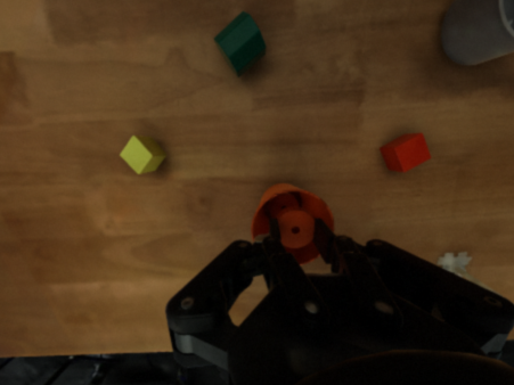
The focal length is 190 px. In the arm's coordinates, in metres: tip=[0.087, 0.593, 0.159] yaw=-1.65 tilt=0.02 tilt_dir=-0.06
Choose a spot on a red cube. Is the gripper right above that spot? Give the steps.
Red cube: at (413, 144)
Spot straight below the gripper: (284, 204)
Gap right in the picture ~ 0.139 m
Gap up in the picture ~ 0.073 m
Picture right, in the arm's axes = (cos(yaw), sin(yaw)) = (cos(-1.65), sin(-1.65)) = (-0.079, -0.997)
Picture up, in the arm's axes = (-sin(yaw), cos(yaw)) = (0.997, -0.079)
Move = gap right * picture right + gap up * picture up = 0.139 * (-0.079, -0.997) + 0.073 * (0.997, -0.079) = (0.062, -0.144) m
New position = tip + move = (0.087, 0.593) + (0.062, -0.144) = (0.149, 0.449) m
Length of the move = sqrt(0.062**2 + (-0.144)**2) = 0.157 m
Lined up (within 0.02 m)? 0.157 >= 0.02, so no
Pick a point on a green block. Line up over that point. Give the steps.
Green block: at (249, 47)
Spot straight below the gripper: (284, 204)
Gap right in the picture ~ -0.041 m
Gap up in the picture ~ 0.163 m
Picture right, in the arm's axes = (cos(yaw), sin(yaw)) = (cos(-1.65), sin(-1.65)) = (-0.079, -0.997)
Picture up, in the arm's axes = (-sin(yaw), cos(yaw)) = (0.997, -0.079)
Move = gap right * picture right + gap up * picture up = -0.041 * (-0.079, -0.997) + 0.163 * (0.997, -0.079) = (0.166, 0.028) m
New position = tip + move = (0.087, 0.593) + (0.166, 0.028) = (0.253, 0.621) m
Length of the move = sqrt(0.166**2 + 0.028**2) = 0.168 m
Lined up before moving (within 0.02 m)? 0.168 >= 0.02, so no
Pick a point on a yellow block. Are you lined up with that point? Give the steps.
Yellow block: at (137, 157)
Spot straight below the gripper: (284, 204)
Gap right in the picture ~ -0.166 m
Gap up in the picture ~ 0.060 m
Picture right, in the arm's axes = (cos(yaw), sin(yaw)) = (cos(-1.65), sin(-1.65)) = (-0.079, -0.997)
Picture up, in the arm's axes = (-sin(yaw), cos(yaw)) = (0.997, -0.079)
Move = gap right * picture right + gap up * picture up = -0.166 * (-0.079, -0.997) + 0.060 * (0.997, -0.079) = (0.073, 0.161) m
New position = tip + move = (0.087, 0.593) + (0.073, 0.161) = (0.160, 0.754) m
Length of the move = sqrt(0.073**2 + 0.161**2) = 0.177 m
Lined up (within 0.02 m)? 0.177 >= 0.02, so no
